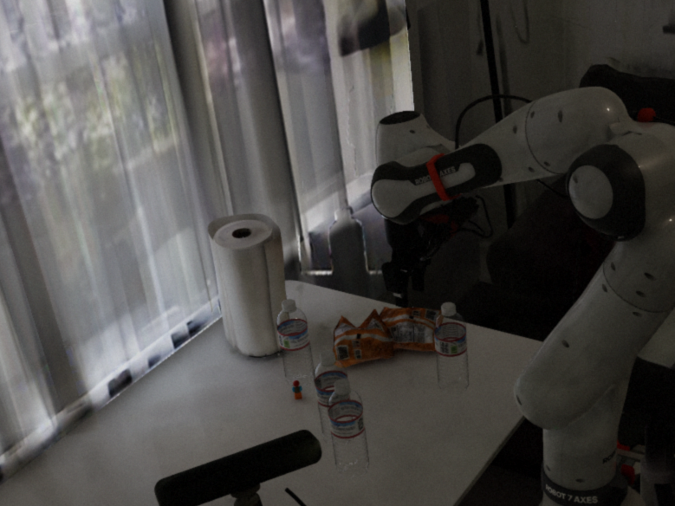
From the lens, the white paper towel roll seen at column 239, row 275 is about 2.1m away.
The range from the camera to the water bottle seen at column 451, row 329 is 1.9m.
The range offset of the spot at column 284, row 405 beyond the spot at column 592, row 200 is 0.8m.
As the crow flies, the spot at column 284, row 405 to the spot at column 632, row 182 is 1.0m.
